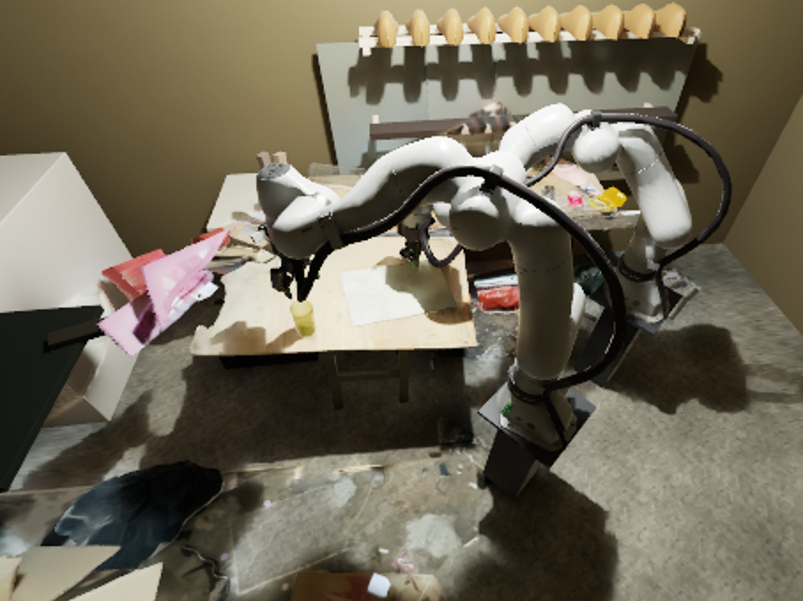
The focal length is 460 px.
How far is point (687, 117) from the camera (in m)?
1.977
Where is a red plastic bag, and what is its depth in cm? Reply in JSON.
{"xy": [485, 297], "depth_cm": 210.4}
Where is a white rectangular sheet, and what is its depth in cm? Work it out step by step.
Position in the image: (405, 296)
Edges: (346, 300), (445, 282)
Size in the image = sqrt((445 - 346)**2 + (300 - 282)**2) = 101 px
Actual size ~ 33.1 cm
Depth = focal length * actual size / size in the image = 460 * 33.1 / 101 = 150.8 cm
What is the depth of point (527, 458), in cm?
133.0
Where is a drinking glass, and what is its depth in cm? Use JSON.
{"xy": [306, 317], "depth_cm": 130.7}
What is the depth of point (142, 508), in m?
1.432
